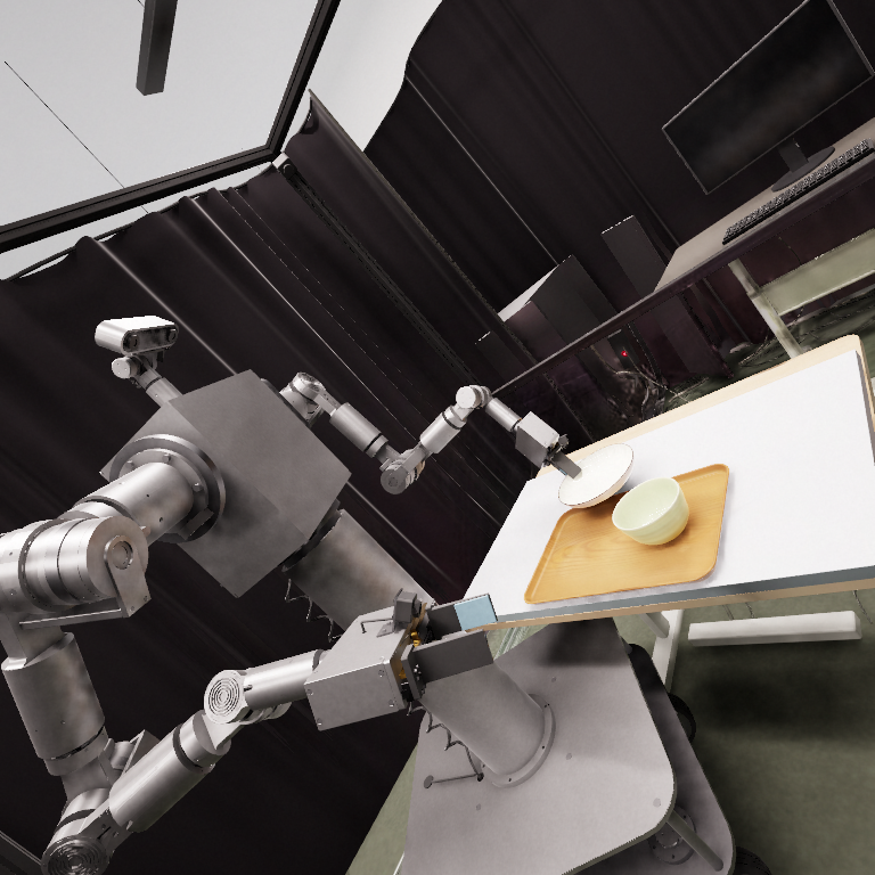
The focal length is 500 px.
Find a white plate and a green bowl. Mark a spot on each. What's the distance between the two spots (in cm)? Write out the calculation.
White plate: pixel (581, 493), depth ~ 105.8 cm
Green bowl: pixel (668, 516), depth ~ 76.9 cm
Difference in the image plane ~ 5.0 cm
Depth difference = 105.8 - 76.9 = 28.9 cm
Distance = sqrt(difference in the image plane**2 + depth difference**2) = sqrt(5.0**2 + 28.9**2) = 29.3 cm
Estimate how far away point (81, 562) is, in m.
0.480
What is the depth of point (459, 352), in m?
2.546
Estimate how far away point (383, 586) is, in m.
0.895
